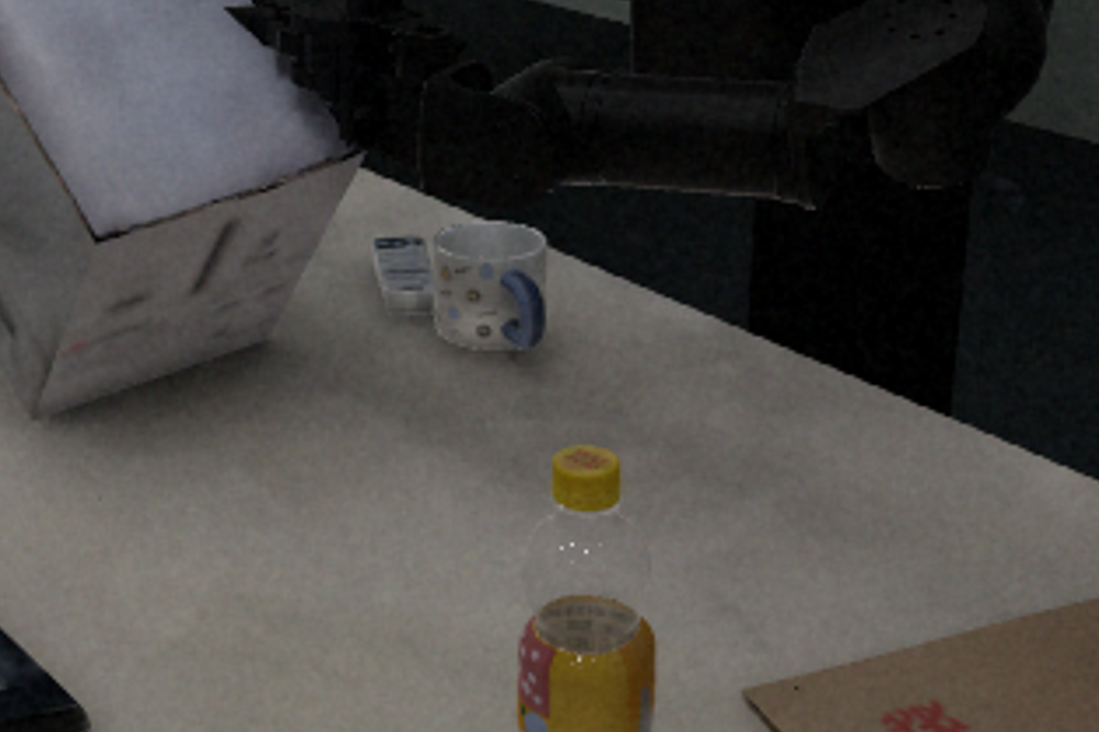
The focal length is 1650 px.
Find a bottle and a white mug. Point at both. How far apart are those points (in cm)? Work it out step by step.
Bottle: pixel (603, 632), depth ≈ 71.1 cm
White mug: pixel (509, 271), depth ≈ 133.2 cm
Offset across the image ≈ 12.7 cm
Depth offset = 133.2 − 71.1 = 62.1 cm
Total distance = √(offset across the image² + depth offset²) = √(12.7² + 62.1²) = 63.4 cm
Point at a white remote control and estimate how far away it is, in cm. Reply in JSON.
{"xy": [407, 274], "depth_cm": 145.8}
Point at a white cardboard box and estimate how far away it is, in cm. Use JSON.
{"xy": [33, 253], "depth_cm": 116.2}
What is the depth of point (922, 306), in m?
1.673
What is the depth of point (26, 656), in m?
0.920
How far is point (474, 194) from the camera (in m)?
1.089
